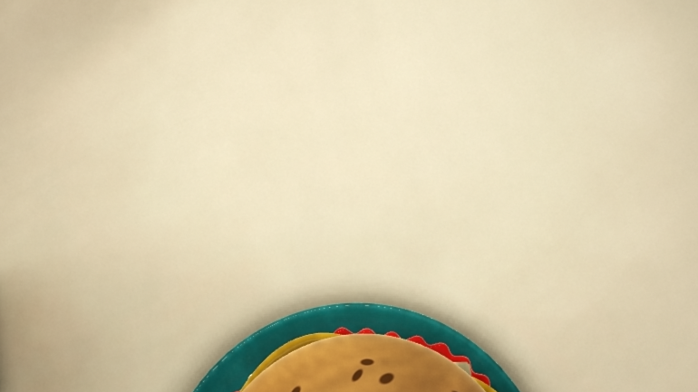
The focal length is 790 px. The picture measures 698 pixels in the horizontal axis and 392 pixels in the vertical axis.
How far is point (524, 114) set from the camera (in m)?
0.236

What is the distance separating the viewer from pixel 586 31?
24.4 cm

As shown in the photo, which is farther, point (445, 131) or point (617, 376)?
point (445, 131)

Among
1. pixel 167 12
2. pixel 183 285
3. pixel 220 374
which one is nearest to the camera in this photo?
pixel 220 374

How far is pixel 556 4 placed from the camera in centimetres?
24.8

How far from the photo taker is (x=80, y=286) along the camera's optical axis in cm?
22.6

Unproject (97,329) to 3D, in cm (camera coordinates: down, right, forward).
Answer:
(3.7, -7.0, 22.1)

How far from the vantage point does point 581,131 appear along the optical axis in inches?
9.17

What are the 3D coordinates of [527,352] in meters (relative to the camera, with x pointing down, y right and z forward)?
(0.043, 0.048, 0.212)

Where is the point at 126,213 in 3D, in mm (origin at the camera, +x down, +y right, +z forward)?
(5, -65, 232)

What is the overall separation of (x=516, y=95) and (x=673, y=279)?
2.76 inches

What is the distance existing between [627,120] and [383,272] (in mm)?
87

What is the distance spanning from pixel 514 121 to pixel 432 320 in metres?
0.069

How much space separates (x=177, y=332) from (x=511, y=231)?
98 mm

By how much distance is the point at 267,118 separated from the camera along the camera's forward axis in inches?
9.46

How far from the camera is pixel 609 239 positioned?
8.72 inches

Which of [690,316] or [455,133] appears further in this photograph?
[455,133]

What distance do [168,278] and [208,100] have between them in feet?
0.184

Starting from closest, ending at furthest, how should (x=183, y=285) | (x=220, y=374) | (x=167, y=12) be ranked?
1. (x=220, y=374)
2. (x=183, y=285)
3. (x=167, y=12)

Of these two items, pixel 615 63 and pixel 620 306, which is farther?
pixel 615 63

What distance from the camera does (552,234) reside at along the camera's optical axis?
22.3 centimetres

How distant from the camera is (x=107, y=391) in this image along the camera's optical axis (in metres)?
0.216

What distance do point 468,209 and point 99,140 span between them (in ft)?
0.370
